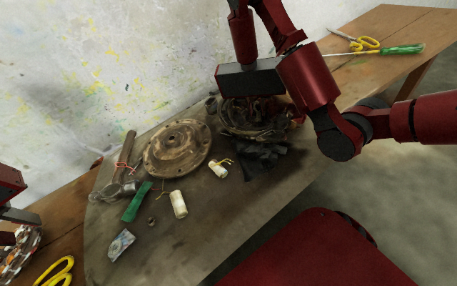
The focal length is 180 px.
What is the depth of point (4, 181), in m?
0.239
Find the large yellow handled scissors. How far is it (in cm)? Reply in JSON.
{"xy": [345, 36], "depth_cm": 74.9}
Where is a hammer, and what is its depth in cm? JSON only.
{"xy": [118, 191], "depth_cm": 49.2}
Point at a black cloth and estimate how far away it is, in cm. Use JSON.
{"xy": [262, 162], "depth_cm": 47.2}
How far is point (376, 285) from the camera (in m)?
0.414
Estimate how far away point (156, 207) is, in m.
0.471
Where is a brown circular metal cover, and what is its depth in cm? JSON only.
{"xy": [171, 142], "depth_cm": 52.3}
